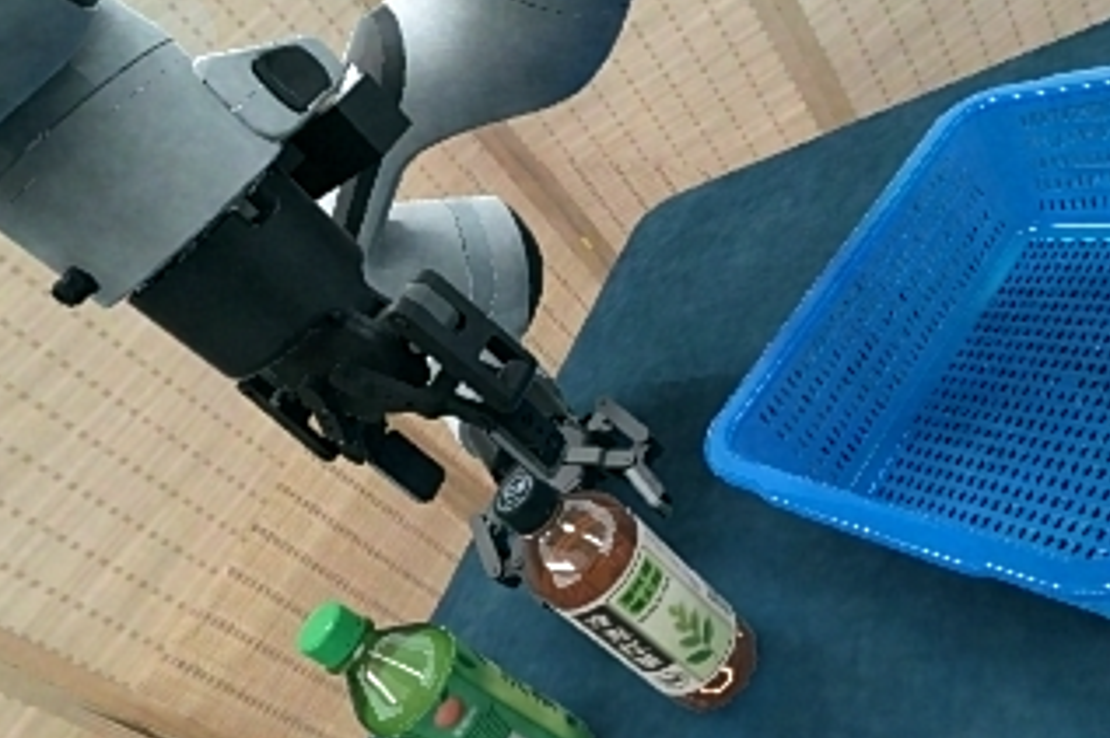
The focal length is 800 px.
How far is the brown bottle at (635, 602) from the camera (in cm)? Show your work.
Actual span ≈ 6.4 cm
Edges: (598, 642), (678, 556)
Span in the image = √((678 − 598)² + (642 − 556)²) = 117 px
Depth = focal length × actual span ÷ span in the image = 800 × 6.4 ÷ 117 = 43.8 cm
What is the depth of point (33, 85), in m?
0.198
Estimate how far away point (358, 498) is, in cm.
123.8
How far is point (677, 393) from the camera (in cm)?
73.9
